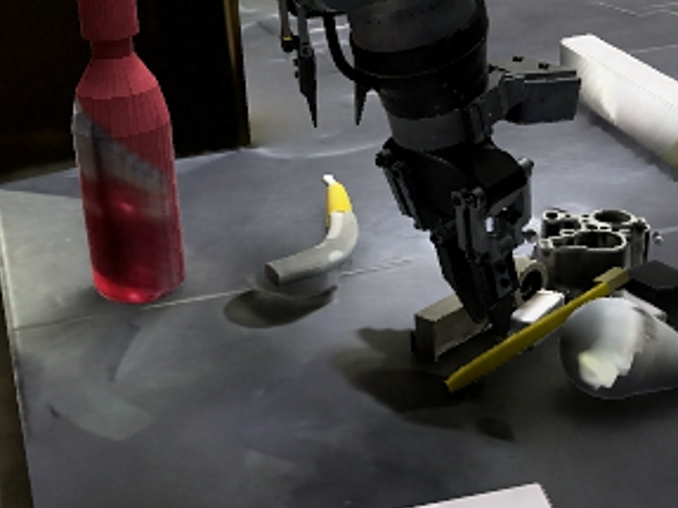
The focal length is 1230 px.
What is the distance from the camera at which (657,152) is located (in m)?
1.072

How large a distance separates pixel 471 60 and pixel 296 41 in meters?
0.305

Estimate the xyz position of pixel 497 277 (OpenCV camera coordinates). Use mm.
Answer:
(86, 13, 695)

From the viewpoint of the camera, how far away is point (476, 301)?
73.7 centimetres

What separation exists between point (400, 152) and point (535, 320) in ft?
0.500

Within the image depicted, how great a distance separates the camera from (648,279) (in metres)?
0.795

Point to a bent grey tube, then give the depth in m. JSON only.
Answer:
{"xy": [324, 263], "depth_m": 0.888}

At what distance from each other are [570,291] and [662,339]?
13.3 cm

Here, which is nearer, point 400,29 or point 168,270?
point 400,29

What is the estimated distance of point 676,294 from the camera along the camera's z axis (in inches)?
30.95

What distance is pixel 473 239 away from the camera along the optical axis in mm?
661

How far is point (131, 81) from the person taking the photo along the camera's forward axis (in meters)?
0.806

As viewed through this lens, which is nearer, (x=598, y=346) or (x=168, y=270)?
(x=598, y=346)

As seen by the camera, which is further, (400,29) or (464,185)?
(464,185)

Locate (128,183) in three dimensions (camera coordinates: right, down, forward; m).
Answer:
(-0.141, -0.048, 0.819)

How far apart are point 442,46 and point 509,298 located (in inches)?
6.79

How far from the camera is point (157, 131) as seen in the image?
819 mm

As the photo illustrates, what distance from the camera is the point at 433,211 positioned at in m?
0.703

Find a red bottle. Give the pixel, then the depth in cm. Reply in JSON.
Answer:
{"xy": [140, 197], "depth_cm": 82.6}

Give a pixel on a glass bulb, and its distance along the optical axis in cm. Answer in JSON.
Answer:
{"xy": [631, 362], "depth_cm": 69.2}
